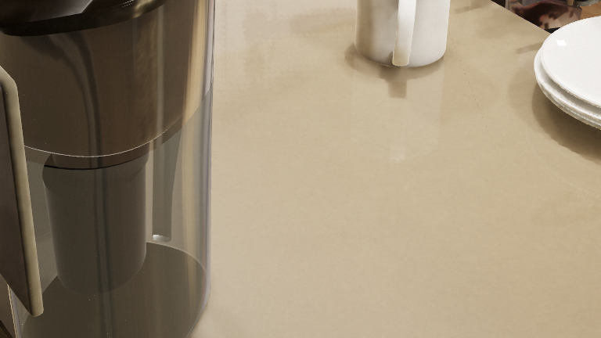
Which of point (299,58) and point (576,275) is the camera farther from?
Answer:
point (299,58)
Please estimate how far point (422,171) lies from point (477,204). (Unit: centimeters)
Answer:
6 cm
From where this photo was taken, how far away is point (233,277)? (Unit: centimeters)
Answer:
85 cm
